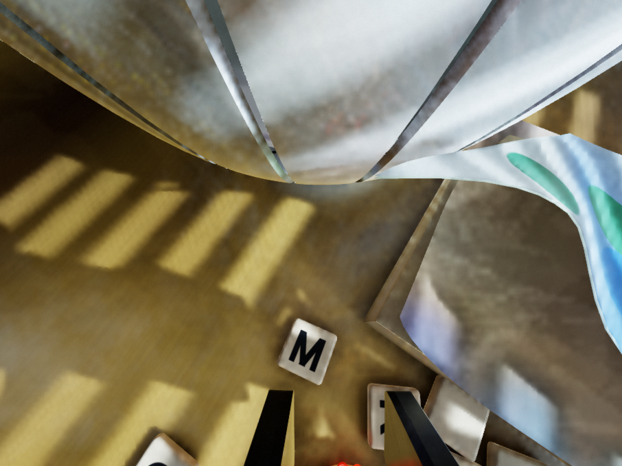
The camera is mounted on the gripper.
- planar end effector move to the small tile at pixel (313,349): left 1 cm / up 1 cm
- the point at (422,216) lateral side relative to the gripper: right
- approach-axis distance from the gripper tips to the point at (332,360): 2 cm
- the point at (422,216) offset above or below gripper aim (wrist camera): up 7 cm
- fingertip aim correction toward the point at (309,220): left 1 cm / up 6 cm
- tool tip to the small tile at pixel (313,349) along axis: 2 cm
